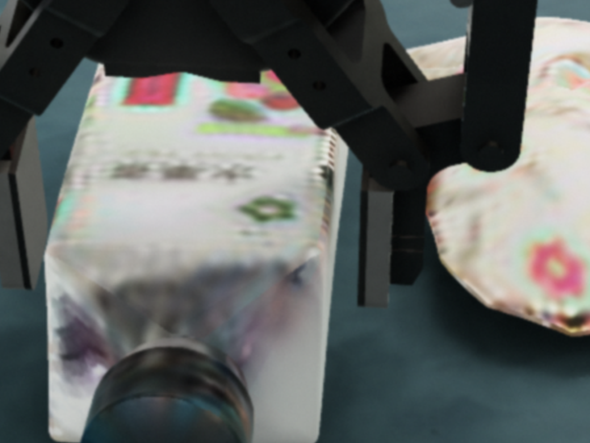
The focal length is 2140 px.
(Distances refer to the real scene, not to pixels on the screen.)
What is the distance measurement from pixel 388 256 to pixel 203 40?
6.8cm

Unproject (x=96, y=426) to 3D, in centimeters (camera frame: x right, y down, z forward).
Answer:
(-3.7, 3.8, 39.4)

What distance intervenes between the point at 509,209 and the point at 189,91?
77 millimetres

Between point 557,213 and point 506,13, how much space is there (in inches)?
3.30

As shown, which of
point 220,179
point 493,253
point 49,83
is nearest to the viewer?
point 49,83

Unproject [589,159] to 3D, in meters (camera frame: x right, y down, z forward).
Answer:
(0.067, -0.014, 0.485)

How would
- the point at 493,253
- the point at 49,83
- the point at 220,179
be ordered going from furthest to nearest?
the point at 493,253
the point at 220,179
the point at 49,83

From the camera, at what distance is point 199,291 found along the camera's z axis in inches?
16.39

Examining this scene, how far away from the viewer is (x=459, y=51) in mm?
579

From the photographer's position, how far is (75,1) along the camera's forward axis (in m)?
0.400

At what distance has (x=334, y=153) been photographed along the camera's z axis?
0.458 metres

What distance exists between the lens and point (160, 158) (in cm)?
45.5

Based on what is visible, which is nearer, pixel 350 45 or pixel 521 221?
pixel 350 45

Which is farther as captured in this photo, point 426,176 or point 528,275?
point 528,275

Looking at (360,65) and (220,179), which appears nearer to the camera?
(360,65)

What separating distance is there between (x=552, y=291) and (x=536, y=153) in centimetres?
3.9

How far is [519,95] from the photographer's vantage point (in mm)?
417

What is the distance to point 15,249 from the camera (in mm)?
459

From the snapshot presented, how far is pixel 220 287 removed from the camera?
0.417 m

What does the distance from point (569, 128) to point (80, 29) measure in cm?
13.9

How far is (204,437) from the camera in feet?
1.291

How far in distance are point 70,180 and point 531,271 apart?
0.340 ft

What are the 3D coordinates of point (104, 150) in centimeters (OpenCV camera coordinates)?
(-4.1, -1.5, 45.9)
